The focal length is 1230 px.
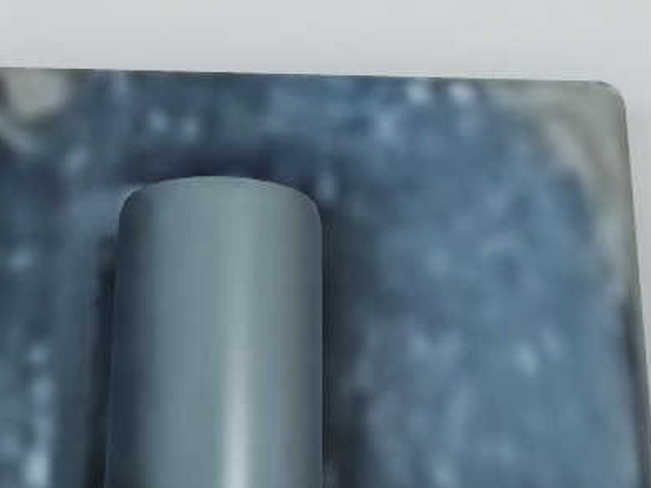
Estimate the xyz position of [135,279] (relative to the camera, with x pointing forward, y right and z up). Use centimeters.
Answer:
(12.9, -2.0, -0.4)

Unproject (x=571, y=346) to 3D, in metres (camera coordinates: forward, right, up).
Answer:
(0.153, 0.030, -0.012)

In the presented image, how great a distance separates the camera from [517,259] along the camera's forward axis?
0.511 ft

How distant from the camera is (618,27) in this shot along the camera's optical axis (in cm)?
21.7

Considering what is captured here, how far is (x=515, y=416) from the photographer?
0.492 feet

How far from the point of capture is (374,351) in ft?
0.495

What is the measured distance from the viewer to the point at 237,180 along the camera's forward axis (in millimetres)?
129

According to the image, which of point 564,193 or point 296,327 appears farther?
point 564,193

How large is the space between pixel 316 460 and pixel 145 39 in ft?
0.336

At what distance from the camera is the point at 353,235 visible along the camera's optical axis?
6.10 inches

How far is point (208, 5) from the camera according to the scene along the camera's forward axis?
0.691ft

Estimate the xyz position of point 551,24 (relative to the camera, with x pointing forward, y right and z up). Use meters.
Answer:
(0.216, 0.039, 0.038)

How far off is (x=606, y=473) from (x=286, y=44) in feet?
0.311

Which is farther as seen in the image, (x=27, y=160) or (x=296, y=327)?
(x=27, y=160)

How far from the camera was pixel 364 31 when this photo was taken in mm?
212

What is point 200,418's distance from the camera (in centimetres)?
12.1

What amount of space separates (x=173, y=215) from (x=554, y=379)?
5.3cm

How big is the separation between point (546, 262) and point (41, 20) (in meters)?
0.100

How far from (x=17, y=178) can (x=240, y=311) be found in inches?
1.74

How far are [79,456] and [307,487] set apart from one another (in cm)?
3.3
